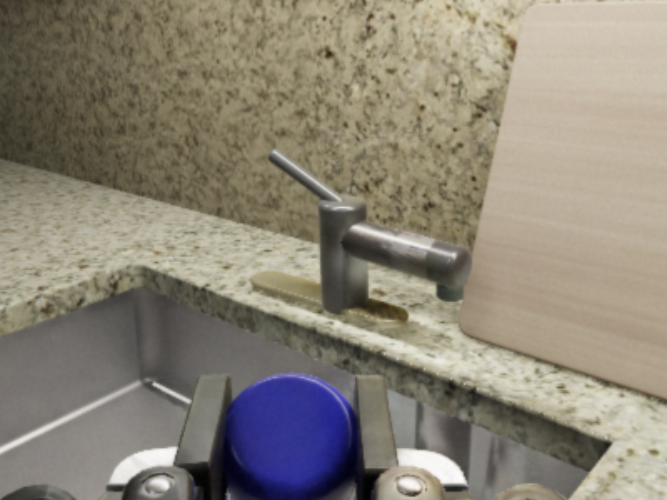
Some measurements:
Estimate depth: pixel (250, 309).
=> Approximately 70.7 centimeters.
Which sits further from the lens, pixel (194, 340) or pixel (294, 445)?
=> Pixel (194, 340).
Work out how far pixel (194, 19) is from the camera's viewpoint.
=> Approximately 91.0 centimeters.
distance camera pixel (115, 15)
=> Approximately 102.3 centimeters.
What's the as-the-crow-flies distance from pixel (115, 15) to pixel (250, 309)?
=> Approximately 57.5 centimeters.
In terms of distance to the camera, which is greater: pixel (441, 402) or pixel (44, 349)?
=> Pixel (44, 349).
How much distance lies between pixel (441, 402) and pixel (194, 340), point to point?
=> Approximately 35.4 centimeters.
